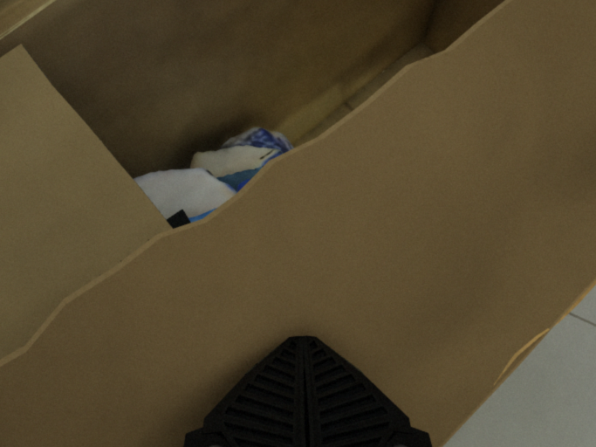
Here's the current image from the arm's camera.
Could you estimate how far the spot at (x=300, y=278) is from the camera?
a) 16.1 centimeters
b) 34.4 centimeters
Answer: a) 16.1 centimeters
What's the camera depth reading for the spot at (x=237, y=159)?
a) 50.7 centimeters
b) 385.4 centimeters
c) 196.0 centimeters
d) 99.7 centimeters
Answer: a) 50.7 centimeters
Report the depth value at the spot at (x=401, y=156).
a) 16.8 centimeters
b) 24.9 centimeters
Answer: a) 16.8 centimeters
What's the camera depth reading for the spot at (x=540, y=79)?
a) 57.9 centimeters
b) 99.0 centimeters
c) 33.9 centimeters
d) 19.8 centimeters
Answer: d) 19.8 centimeters
Tell which is farther away: the spot at (x=433, y=432) or the spot at (x=187, y=50).
a) the spot at (x=433, y=432)
b) the spot at (x=187, y=50)
Answer: b) the spot at (x=187, y=50)
Please tell me the depth of the spot at (x=222, y=228) as seen from the camera.
a) 6.6 centimeters
b) 1.4 centimeters
c) 14.4 centimeters
d) 3.0 centimeters
Answer: c) 14.4 centimeters
distance from the spot at (x=300, y=278) to the spot at (x=187, y=50)?
a) 34.3 centimeters
b) 67.6 centimeters
Answer: a) 34.3 centimeters
